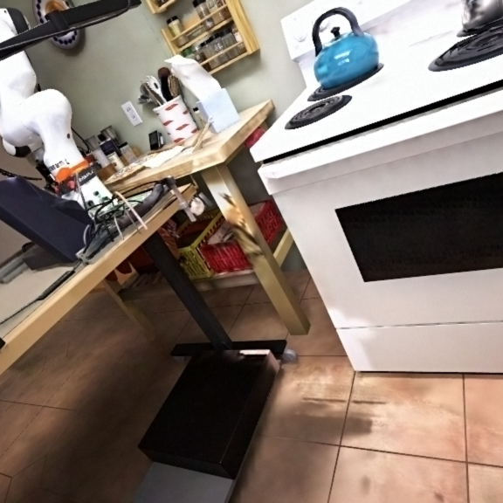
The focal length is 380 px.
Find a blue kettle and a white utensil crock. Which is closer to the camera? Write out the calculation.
Blue kettle: pixel (340, 65), depth ≈ 108.0 cm
White utensil crock: pixel (176, 122), depth ≈ 170.9 cm
Compare the depths: 108.0 < 170.9
Closer: blue kettle
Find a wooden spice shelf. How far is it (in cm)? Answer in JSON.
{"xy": [235, 14], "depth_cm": 138.3}
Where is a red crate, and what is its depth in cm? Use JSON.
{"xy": [229, 253], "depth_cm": 165.1}
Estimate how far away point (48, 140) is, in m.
1.144
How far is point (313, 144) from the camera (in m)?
0.953
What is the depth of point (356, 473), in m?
1.128
